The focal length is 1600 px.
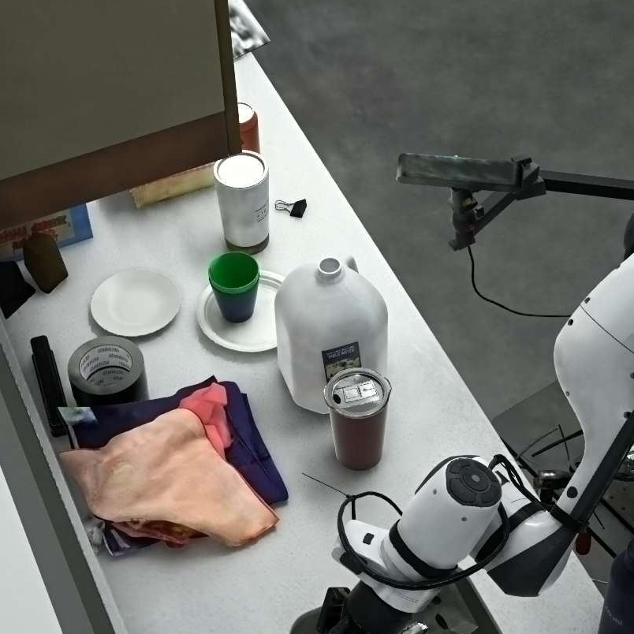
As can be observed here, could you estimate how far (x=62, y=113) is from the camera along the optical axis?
6.189 feet

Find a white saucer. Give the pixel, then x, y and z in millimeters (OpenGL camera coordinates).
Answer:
(139, 309), at (-283, 12, -2544)

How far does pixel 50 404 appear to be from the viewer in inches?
93.42

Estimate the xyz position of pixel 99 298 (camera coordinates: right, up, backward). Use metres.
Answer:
(-0.346, 0.030, -2.552)

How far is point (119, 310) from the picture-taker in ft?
8.347

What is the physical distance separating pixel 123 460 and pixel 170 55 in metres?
0.631

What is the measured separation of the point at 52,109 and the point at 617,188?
936 millimetres

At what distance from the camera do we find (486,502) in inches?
69.18

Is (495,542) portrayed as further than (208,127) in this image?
No

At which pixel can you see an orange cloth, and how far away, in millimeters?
[191, 469], 2247 millimeters

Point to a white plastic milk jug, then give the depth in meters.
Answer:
(336, 327), 2.259 meters

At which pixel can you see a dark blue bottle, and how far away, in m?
(630, 600), 1.990 m

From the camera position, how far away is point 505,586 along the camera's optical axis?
1830 millimetres

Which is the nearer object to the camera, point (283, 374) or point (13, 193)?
point (13, 193)

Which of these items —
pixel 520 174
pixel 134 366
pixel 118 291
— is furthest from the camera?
pixel 118 291

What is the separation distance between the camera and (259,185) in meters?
2.505

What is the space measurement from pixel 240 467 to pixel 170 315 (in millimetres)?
324

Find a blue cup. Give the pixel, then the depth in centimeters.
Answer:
(226, 302), 247.1 centimeters

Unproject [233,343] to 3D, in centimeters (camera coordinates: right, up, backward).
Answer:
(-13.0, -4.1, -249.3)

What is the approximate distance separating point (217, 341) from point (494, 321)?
4.344ft

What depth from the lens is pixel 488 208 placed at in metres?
2.334

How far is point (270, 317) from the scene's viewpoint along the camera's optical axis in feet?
8.292
